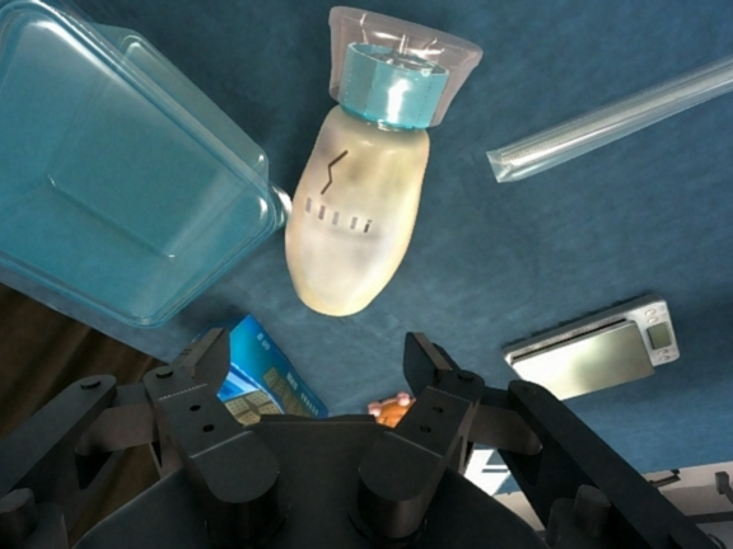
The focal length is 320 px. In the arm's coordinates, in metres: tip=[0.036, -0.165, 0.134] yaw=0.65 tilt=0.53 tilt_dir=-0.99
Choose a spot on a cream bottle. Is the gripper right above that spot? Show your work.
Cream bottle: at (325, 238)
Where the gripper would land: (322, 284)
Offset right in the picture ≈ 0.000 m
Offset up in the picture ≈ 0.031 m
Picture right, in the arm's axes = (cos(yaw), sin(yaw)) = (cos(0.65), sin(0.65)) = (0.796, 0.605)
Picture up, in the arm's axes = (-sin(yaw), cos(yaw)) = (-0.605, 0.796)
Move = offset right × picture right + offset up × picture up = 0.000 × (0.796, 0.605) + 0.031 × (-0.605, 0.796) = (-0.019, 0.025) m
Target = tip + move = (0.036, -0.165) + (-0.019, 0.025) = (0.017, -0.140) m
Distance to move = √((-0.019)² + 0.025²) = 0.031 m
Lined up (within 0.02 m)? 0.031 ≥ 0.02, so no
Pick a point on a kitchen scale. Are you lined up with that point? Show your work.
Kitchen scale: at (569, 351)
Where the gripper would land: (322, 284)
Offset right in the picture ≈ 0.212 m
Offset up in the picture ≈ -0.092 m
Picture right, in the arm's axes = (cos(yaw), sin(yaw)) = (cos(0.65), sin(0.65)) = (0.796, 0.605)
Picture up, in the arm's axes = (-sin(yaw), cos(yaw)) = (-0.605, 0.796)
Move = offset right × picture right + offset up × picture up = 0.212 × (0.796, 0.605) + (-0.092) × (-0.605, 0.796) = (0.224, 0.055) m
Target = tip + move = (0.036, -0.165) + (0.224, 0.055) = (0.260, -0.110) m
Distance to move = √(0.224² + 0.055²) = 0.231 m
Lined up (within 0.02 m)? 0.231 ≥ 0.02, so no
